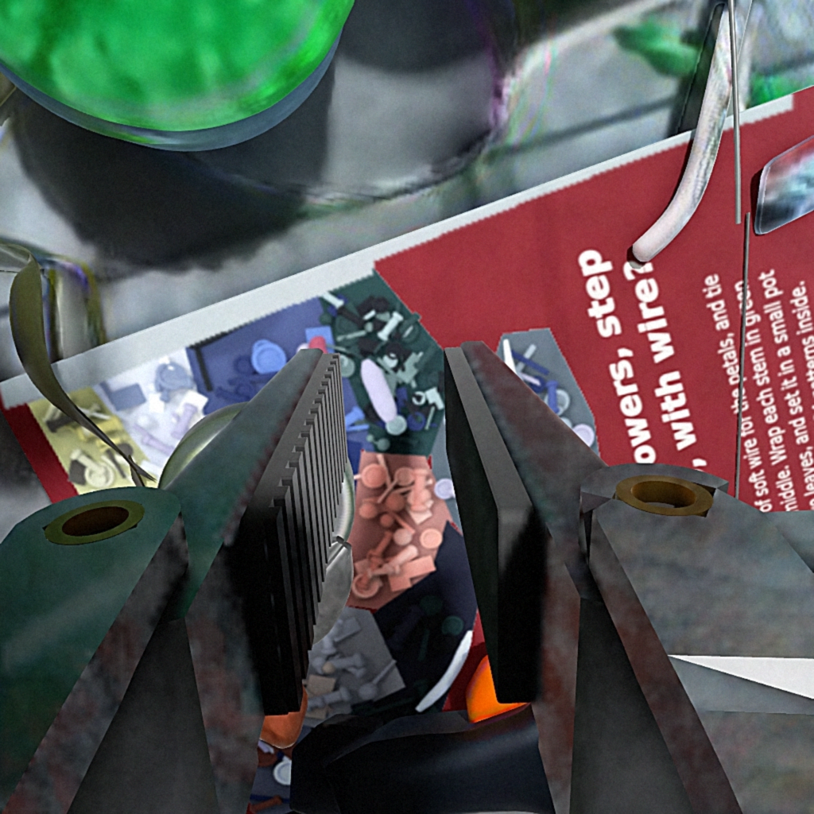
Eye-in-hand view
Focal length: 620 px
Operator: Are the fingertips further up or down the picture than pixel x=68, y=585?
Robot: In the picture, the fingertips appear further up.
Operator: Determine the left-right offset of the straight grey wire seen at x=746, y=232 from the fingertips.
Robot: Approximately 9.6 centimetres right.
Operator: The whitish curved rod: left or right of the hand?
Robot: Going by the photo, right.
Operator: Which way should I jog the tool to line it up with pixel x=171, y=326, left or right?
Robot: Pretty sure it's left.
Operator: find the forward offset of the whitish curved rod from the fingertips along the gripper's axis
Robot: About 6.1 centimetres along the axis.
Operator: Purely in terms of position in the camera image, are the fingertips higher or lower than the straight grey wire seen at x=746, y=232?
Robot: In the camera image, the fingertips appear lower than the straight grey wire seen at x=746, y=232.
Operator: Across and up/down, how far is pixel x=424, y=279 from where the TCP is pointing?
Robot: 0.8 centimetres right and 1.6 centimetres up in the gripper's frame.
